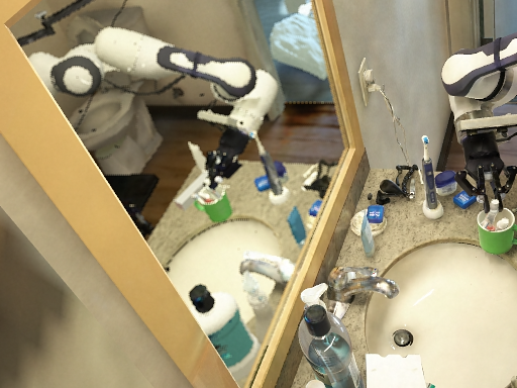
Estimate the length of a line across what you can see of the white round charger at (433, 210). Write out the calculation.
True span: about 4.7 cm
Edge pixels: (423, 210), (443, 210)
Apparent span = 443 - 423 = 20 px
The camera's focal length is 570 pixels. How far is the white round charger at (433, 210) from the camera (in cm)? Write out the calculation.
Distance from the camera = focal length * true span / apparent span = 570 * 4.7 / 20 = 133.9 cm
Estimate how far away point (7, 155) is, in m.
0.571
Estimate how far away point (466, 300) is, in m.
1.377
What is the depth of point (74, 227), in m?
0.630
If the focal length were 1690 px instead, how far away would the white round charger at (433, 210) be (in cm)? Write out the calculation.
Distance from the camera = focal length * true span / apparent span = 1690 * 4.7 / 20 = 397.1 cm
